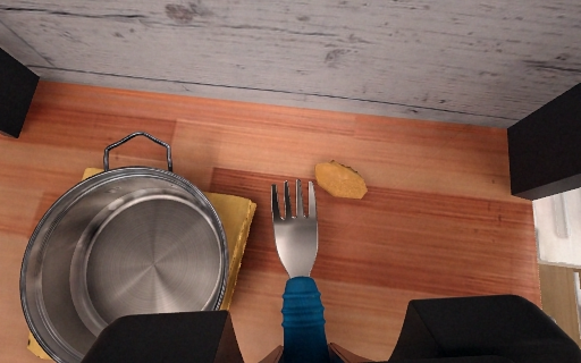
How far to the left or right of where the gripper is pointing is the silver metal pot at column 72, row 278, in centimetres? Digits only. Use signs: + is right.
-12.7
Forward gap along the tool axis between gripper tips and the silver metal pot at column 72, row 278, in centimetres? Digits only.
3.4
Should the arm shift up or down, in the image from its camera, to be aimed at the silver metal pot at column 72, row 278?
up
